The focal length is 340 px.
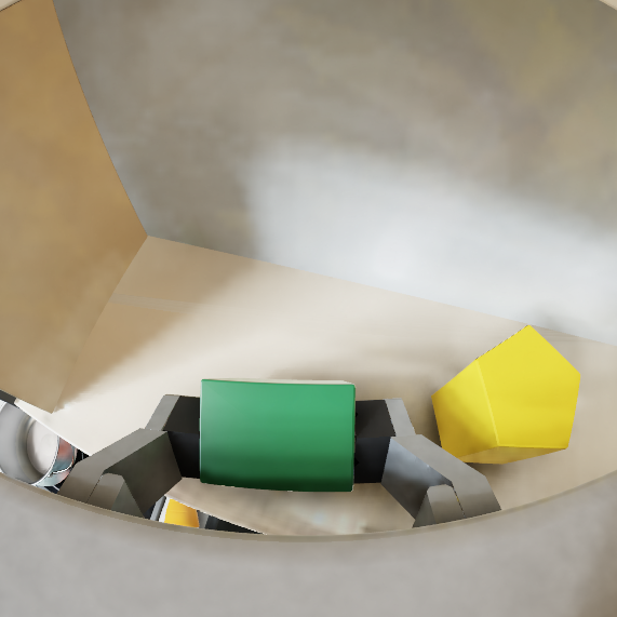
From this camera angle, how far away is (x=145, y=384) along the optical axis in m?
0.122

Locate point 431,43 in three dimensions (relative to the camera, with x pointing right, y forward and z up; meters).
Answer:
(0.028, 0.057, 0.058)

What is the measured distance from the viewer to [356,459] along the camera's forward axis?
81 millimetres

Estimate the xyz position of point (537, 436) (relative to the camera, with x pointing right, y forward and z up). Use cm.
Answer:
(6.2, 7.5, -3.6)

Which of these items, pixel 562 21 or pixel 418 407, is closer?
pixel 562 21

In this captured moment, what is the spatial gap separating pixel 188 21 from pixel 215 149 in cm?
4.4

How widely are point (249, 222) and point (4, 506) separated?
0.120 m

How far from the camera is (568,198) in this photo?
7.7 centimetres

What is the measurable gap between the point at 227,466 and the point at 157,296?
9.1 cm

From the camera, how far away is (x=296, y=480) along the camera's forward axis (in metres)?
0.074

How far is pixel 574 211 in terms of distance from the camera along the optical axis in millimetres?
80

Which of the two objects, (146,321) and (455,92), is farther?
(146,321)

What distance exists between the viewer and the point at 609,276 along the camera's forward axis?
0.095m

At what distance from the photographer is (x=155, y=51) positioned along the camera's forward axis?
7.1 cm

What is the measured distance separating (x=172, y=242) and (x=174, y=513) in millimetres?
280

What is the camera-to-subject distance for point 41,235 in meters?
0.092

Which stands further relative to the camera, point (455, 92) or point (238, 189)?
point (238, 189)

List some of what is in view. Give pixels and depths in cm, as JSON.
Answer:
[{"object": "green block", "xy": [318, 455], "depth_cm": 7.5}, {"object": "yellow block", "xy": [508, 392], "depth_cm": 8.2}]
